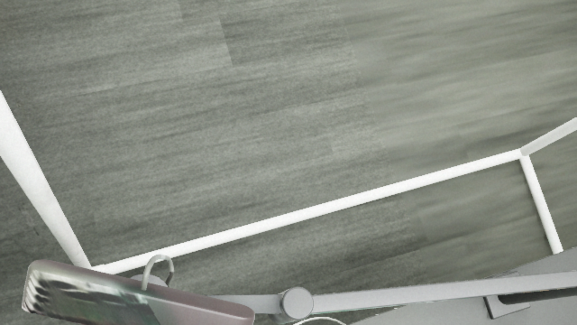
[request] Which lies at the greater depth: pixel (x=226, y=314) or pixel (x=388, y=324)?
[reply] Pixel (x=388, y=324) is deeper.
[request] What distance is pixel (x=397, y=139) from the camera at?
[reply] 2.17 metres from the camera.
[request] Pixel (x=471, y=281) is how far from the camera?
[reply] Somewhere near 0.69 metres.
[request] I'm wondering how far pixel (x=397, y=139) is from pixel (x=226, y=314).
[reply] The distance is about 1.72 metres.
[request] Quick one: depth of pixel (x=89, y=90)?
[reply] Somewhere near 2.01 metres.
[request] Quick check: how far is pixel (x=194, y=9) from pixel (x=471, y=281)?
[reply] I'd say 1.66 metres.
